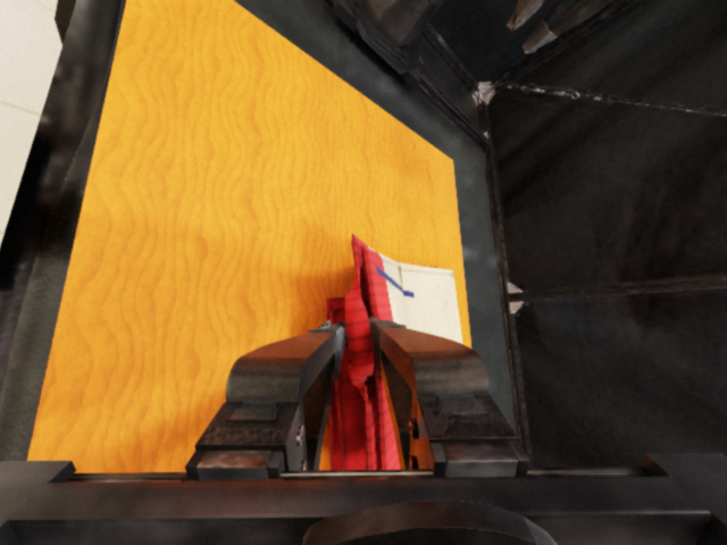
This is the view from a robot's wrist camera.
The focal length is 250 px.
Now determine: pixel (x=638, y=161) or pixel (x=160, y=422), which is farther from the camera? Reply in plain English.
Probably pixel (x=638, y=161).
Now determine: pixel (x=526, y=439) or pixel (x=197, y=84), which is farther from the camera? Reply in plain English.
Probably pixel (x=526, y=439).
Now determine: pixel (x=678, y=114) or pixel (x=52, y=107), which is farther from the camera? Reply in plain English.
Probably pixel (x=678, y=114).
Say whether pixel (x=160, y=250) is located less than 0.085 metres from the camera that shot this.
No
